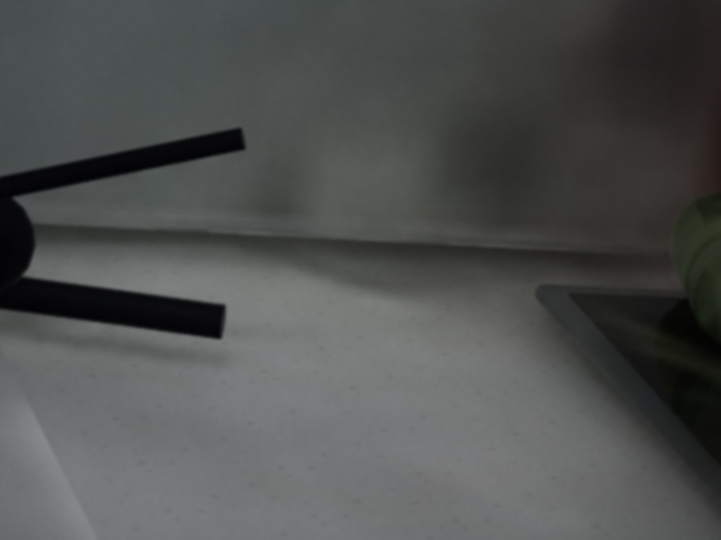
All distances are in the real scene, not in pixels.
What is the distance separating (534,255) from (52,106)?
161mm

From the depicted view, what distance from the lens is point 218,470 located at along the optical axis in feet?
3.042

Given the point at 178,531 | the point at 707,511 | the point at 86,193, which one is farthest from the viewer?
the point at 86,193

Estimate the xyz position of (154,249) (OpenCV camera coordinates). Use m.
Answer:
(-0.061, -0.006, 1.124)

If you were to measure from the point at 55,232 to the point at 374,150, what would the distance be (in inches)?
3.88

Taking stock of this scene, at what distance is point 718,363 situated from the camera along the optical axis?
1.039m

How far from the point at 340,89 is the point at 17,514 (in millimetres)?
297

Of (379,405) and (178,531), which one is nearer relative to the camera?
(178,531)

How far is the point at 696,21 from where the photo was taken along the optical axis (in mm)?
1152

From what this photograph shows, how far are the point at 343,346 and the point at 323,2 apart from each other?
0.410 feet

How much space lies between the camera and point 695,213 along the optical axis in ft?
3.568

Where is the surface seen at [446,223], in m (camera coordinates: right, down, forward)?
(0.026, -0.014, 1.151)

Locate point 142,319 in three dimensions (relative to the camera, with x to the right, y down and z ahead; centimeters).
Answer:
(-5.8, 1.3, 100.6)

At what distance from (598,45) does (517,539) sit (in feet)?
0.915

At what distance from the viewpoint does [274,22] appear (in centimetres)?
112.0

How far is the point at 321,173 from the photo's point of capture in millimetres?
1137

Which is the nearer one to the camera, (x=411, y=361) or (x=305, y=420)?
(x=305, y=420)

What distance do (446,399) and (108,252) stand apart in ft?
0.486

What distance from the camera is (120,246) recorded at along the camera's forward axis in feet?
3.685

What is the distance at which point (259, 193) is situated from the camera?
113.4 cm

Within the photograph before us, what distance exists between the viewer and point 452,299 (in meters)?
1.109

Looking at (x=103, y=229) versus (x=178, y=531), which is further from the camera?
(x=103, y=229)

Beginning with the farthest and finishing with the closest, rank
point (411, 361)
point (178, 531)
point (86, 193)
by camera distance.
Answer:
point (86, 193), point (411, 361), point (178, 531)
